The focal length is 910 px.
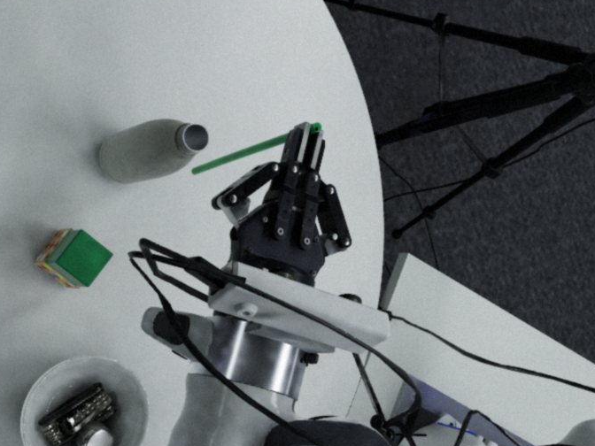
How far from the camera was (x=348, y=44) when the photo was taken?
90.29 inches

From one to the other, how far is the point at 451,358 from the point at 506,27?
138.3cm

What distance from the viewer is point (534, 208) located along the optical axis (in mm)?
2602

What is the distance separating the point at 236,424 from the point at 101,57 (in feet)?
2.237

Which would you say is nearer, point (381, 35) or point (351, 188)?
point (351, 188)

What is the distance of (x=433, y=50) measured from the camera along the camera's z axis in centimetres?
243.3

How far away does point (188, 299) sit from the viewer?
4.124 feet

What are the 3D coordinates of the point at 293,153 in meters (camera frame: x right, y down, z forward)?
(-0.003, -0.058, 0.760)

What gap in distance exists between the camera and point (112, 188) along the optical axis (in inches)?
47.59

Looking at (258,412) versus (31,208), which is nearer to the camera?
(258,412)

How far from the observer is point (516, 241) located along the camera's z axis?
256.2 cm

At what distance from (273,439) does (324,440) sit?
3.8 cm

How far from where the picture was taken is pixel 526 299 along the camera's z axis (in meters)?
2.573

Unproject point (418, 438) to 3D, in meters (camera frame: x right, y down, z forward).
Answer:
(0.185, 0.330, 1.389)

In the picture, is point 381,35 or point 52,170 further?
point 381,35

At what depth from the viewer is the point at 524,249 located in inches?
101.45

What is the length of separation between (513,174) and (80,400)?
171.7 cm
